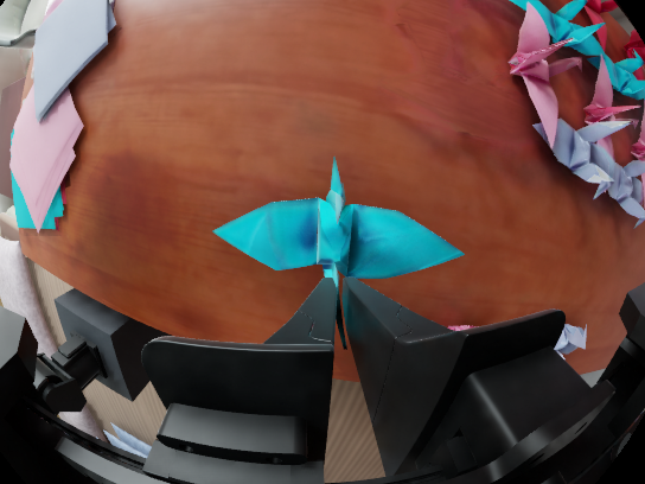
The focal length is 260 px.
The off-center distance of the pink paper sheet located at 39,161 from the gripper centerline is 33.6 cm left.
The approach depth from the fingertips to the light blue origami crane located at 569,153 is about 4.7 cm.
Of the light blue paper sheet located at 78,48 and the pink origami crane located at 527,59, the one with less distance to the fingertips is the pink origami crane.
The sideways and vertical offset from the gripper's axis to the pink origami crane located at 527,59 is 14.3 cm right and 13.6 cm up.
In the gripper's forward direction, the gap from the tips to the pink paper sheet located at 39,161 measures 11.7 cm.
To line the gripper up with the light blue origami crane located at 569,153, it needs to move 20.1 cm right.
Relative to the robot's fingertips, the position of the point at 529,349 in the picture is lower.
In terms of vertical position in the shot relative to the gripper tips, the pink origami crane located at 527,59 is further up.
